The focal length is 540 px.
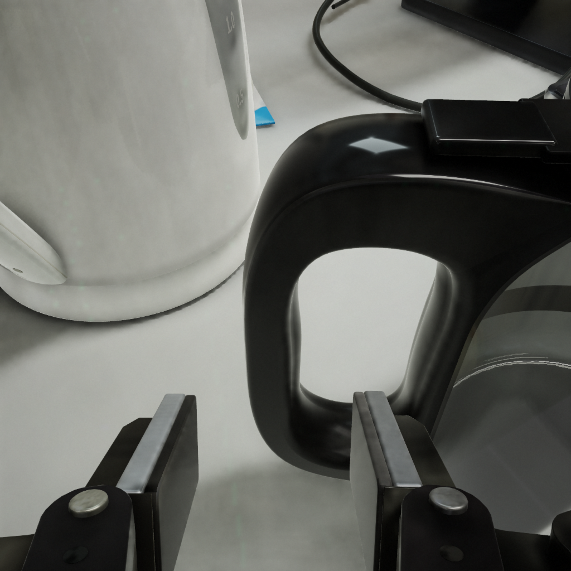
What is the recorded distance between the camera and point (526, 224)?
105 millimetres

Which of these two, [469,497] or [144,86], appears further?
[144,86]

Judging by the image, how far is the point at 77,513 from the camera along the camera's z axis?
7.2 centimetres

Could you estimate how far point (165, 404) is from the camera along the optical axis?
11.1cm

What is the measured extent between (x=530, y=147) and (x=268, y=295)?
0.06 meters

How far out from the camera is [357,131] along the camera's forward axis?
0.11 m

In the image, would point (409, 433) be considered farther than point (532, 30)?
No

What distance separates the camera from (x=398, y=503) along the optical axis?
0.08 meters

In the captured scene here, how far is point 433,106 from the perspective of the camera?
0.11 m

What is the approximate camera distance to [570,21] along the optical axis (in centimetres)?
51.8

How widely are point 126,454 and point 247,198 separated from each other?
0.647 ft

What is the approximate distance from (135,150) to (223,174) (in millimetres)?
48

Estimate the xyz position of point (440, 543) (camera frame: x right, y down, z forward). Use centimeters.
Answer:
(1.9, 3.2, 6.8)

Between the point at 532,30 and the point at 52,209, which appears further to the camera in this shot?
the point at 532,30

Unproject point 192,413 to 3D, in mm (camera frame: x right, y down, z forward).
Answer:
(-19, 27, 113)

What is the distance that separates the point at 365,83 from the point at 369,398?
1.264 ft

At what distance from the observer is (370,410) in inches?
4.25

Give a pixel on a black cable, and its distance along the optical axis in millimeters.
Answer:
(338, 67), 461 millimeters
